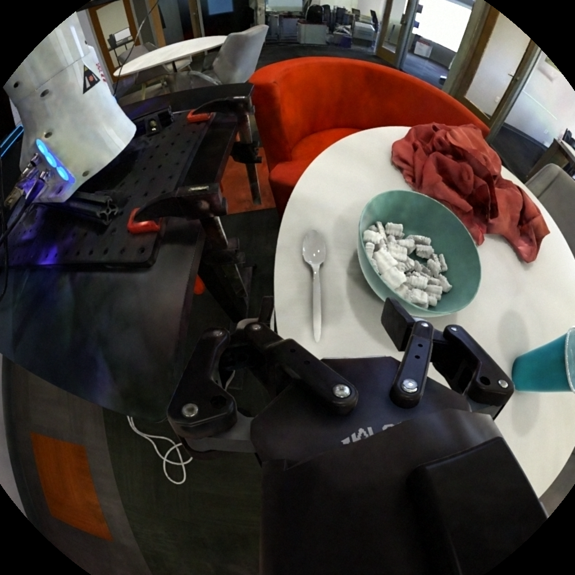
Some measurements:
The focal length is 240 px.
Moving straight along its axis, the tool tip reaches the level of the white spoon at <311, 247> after 0.15 meters.
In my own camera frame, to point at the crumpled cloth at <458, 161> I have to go up.
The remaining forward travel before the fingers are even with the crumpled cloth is 0.21 meters.
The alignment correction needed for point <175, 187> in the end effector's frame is 0.16 meters left and 0.09 meters up.
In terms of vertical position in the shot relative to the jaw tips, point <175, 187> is further up.
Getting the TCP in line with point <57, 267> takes 0.33 meters left and 0.02 meters up.
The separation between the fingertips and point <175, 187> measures 0.21 meters.
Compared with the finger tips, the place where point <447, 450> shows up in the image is lower.
